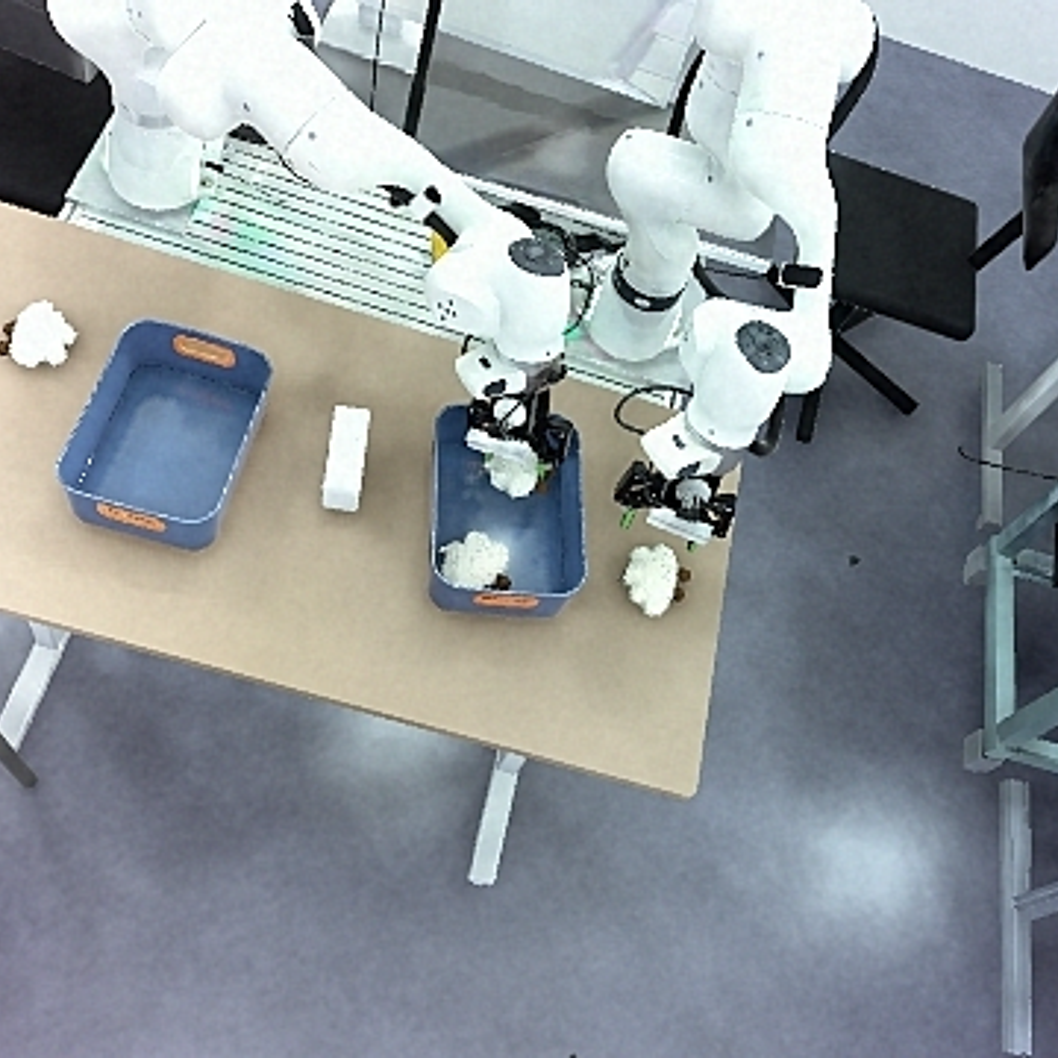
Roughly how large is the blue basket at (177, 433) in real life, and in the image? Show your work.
Physical span ≈ 29.1 cm
Edges: (123, 533), (201, 332)
Span in pixels = √((201 − 123)² + (533 − 332)²) = 216 px
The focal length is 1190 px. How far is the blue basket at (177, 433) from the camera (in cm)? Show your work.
Depth = focal length × physical span ÷ span in pixels = 1190 × 29.1 ÷ 216 = 160.3 cm
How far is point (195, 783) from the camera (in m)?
2.26
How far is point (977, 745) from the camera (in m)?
2.61
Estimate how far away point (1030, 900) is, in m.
2.42
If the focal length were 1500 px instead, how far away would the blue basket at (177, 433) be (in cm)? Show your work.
Depth = focal length × physical span ÷ span in pixels = 1500 × 29.1 ÷ 216 = 202.1 cm
